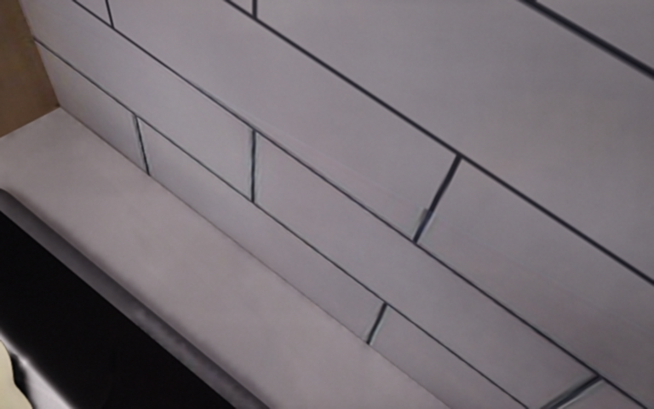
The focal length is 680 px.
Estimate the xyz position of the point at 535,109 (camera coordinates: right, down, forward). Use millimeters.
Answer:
(33, -15, 107)

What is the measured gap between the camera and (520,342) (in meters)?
0.16

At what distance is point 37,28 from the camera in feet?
0.71

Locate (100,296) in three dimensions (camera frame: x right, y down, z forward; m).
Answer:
(-0.072, 0.029, 0.217)

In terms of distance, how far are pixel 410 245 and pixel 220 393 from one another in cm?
8.3

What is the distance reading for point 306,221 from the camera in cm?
18.8

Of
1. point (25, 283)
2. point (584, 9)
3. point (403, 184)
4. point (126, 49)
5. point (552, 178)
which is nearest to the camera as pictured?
point (584, 9)

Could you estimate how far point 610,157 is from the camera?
0.340ft

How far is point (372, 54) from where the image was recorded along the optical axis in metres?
0.12

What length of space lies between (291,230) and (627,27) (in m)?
0.12

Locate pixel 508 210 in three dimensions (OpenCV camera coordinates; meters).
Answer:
(0.034, 0.001, 0.128)

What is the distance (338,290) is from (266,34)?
9.3 cm

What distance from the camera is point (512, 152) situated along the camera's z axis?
11.7 cm

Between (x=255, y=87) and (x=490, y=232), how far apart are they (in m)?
0.06

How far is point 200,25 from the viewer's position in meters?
0.15

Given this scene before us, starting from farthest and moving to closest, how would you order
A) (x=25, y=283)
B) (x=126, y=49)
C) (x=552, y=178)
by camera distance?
(x=25, y=283) → (x=126, y=49) → (x=552, y=178)

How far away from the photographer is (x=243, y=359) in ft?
0.71

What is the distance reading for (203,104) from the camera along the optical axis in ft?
0.59

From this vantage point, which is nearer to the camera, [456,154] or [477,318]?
[456,154]

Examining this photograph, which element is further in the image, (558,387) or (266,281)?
(266,281)

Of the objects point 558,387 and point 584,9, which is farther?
point 558,387

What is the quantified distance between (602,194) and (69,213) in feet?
0.60

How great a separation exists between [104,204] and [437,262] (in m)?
0.13
